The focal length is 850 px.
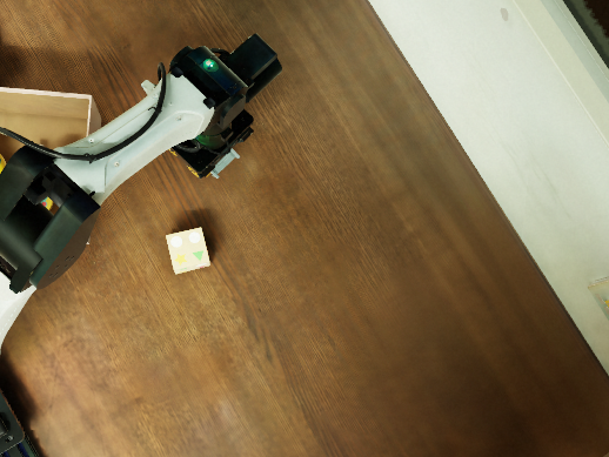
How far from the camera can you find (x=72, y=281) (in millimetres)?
1203

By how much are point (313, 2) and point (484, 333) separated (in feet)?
1.86

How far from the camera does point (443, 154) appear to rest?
1.29 metres

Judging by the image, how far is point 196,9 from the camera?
129.3 cm

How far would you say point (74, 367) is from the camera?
1182 millimetres

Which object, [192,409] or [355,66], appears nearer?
[192,409]

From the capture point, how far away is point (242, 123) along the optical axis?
1111mm

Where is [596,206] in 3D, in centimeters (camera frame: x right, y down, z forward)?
(35.9, -2.7, 102.2)

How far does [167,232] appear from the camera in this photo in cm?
122.8

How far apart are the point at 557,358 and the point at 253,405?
0.45m

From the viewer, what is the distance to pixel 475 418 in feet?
4.01

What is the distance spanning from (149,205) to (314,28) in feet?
1.21

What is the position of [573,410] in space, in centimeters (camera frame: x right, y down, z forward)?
(39.7, 26.9, 123.8)

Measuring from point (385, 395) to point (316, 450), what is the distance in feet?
0.40

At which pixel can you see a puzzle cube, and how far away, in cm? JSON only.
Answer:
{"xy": [185, 242], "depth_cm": 117.8}

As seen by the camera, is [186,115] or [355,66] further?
[355,66]

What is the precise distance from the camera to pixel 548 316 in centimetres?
126.1
